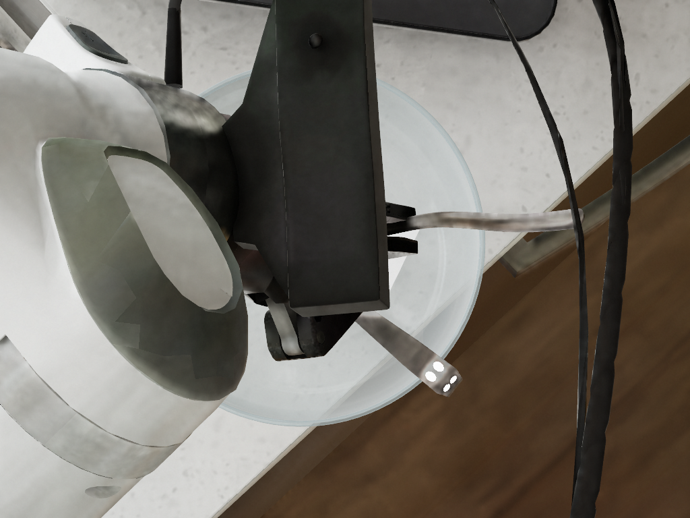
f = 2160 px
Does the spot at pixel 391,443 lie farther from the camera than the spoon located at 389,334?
Yes
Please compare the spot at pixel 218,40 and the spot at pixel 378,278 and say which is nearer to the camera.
The spot at pixel 378,278
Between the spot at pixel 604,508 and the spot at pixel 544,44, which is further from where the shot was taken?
The spot at pixel 604,508
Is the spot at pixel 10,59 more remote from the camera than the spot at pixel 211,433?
No
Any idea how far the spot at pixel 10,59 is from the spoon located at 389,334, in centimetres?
Around 32.0 cm
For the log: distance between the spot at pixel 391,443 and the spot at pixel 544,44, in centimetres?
Around 92.9 cm
